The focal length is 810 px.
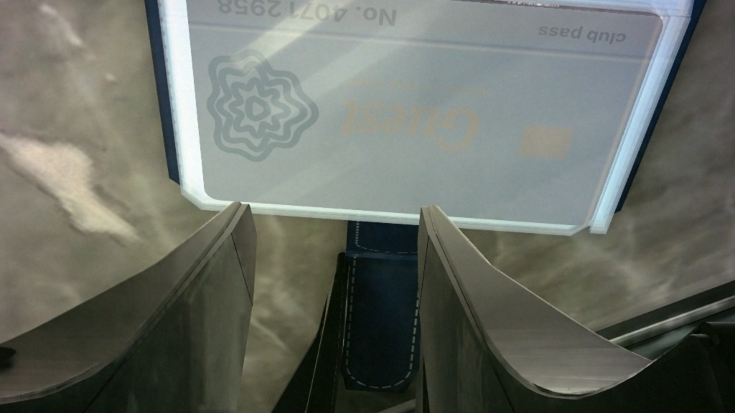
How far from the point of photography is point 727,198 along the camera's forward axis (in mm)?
194

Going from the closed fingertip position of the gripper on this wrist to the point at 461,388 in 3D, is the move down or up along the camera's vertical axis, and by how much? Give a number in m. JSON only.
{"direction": "down", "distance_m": 0.024}

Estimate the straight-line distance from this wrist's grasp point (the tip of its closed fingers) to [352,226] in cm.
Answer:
5.7

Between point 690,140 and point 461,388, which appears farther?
point 690,140

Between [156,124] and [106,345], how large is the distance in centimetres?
11.0

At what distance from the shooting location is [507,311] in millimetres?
90

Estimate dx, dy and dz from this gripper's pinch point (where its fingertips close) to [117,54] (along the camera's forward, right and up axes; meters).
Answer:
(0.028, -0.046, 0.030)

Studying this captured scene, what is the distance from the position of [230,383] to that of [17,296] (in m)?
0.126

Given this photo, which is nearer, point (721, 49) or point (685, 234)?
point (721, 49)

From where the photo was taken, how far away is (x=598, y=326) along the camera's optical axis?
0.754 feet

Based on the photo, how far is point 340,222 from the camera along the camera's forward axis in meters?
0.204

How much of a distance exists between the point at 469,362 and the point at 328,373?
0.367 ft

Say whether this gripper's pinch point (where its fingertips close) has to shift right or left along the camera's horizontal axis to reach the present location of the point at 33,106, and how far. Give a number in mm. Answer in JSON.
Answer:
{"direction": "left", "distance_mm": 68}

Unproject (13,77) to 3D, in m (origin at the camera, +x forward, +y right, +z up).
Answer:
(0.175, -0.076, 0.028)

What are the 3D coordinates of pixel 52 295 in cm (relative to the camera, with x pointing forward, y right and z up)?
(22.7, -8.8, -2.5)

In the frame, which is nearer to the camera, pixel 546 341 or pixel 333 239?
pixel 546 341

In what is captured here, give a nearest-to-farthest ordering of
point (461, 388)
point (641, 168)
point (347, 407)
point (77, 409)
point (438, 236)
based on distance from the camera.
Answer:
point (77, 409) < point (461, 388) < point (438, 236) < point (641, 168) < point (347, 407)

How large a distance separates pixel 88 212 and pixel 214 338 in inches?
3.96

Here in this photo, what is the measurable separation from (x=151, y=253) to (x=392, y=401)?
0.094 metres

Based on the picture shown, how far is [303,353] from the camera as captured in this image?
0.798 ft

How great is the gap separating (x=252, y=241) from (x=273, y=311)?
0.282 feet

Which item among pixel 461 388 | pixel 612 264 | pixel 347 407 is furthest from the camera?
pixel 347 407

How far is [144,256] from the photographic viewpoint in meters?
0.215

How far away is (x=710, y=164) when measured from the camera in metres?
0.187

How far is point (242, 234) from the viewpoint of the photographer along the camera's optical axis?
5.36 inches

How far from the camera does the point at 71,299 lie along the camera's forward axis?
0.749 feet

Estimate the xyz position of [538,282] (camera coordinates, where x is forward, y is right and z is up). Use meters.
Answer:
(0.217, 0.046, -0.020)
